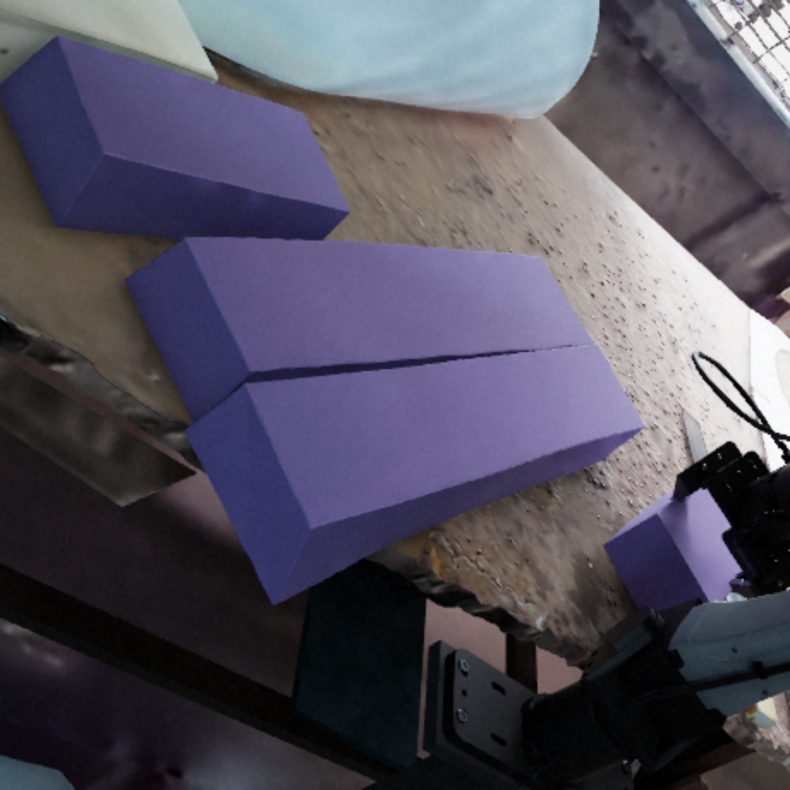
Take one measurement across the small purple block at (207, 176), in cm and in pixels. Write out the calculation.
Real size ≈ 25.3 cm
Opposite edges: (7, 115), (343, 218)
Size in the image = √((343 − 7)² + (218 − 115)²) = 351 px
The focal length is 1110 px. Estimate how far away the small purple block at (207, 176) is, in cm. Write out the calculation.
Depth = focal length × real size / size in the image = 1110 × 25.3 / 351 = 80.0 cm
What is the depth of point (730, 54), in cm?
198.8
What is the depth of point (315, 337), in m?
0.752
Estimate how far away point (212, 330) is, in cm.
69.2
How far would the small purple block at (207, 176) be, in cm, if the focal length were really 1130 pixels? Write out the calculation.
Depth = focal length × real size / size in the image = 1130 × 25.3 / 351 = 81.5 cm
